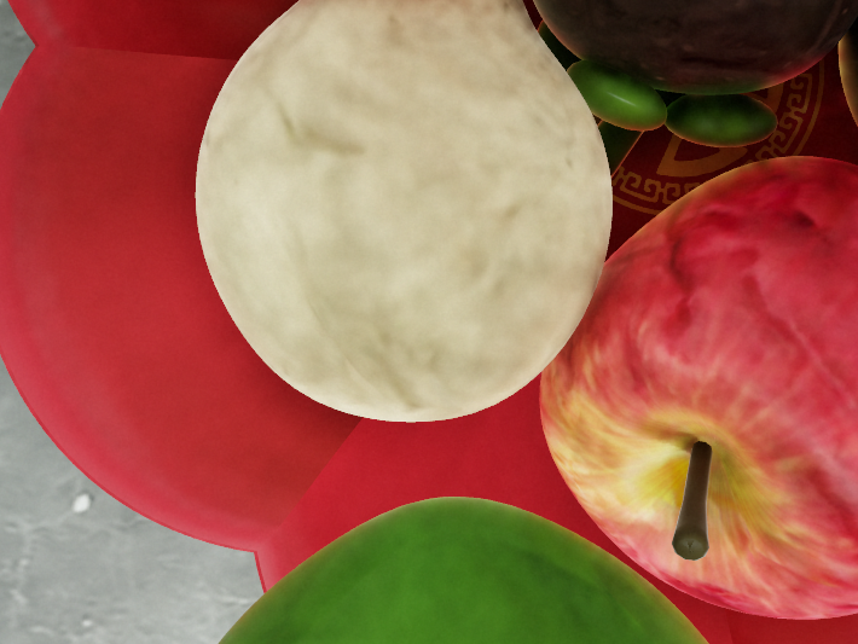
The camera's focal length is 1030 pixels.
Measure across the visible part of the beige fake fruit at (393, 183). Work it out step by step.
True size ≈ 6.8 cm
Edges: (291, 7), (514, 393)
Size in the image = √((514 - 291)² + (393 - 7)²) = 446 px
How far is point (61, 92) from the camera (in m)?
0.164
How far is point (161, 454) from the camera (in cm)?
16.7
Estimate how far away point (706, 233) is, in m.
0.153
